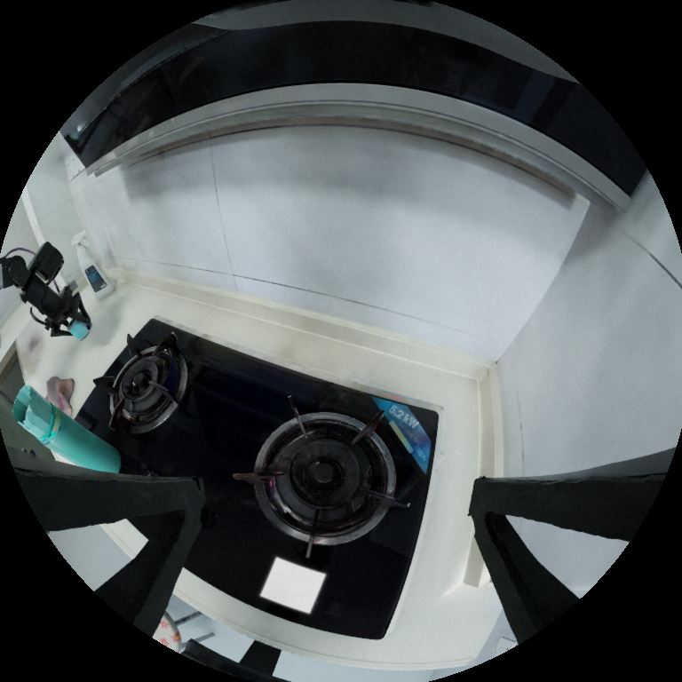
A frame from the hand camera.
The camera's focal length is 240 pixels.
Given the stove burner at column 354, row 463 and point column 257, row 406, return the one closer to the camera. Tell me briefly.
Looks like the stove burner at column 354, row 463.
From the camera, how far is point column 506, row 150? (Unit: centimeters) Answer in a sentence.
It's about 13.6 centimeters away.
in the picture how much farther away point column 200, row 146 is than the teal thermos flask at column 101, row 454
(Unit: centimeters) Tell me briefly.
Close to 5.1 centimeters.
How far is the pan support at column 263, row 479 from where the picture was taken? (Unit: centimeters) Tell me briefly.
About 28.9 centimeters.
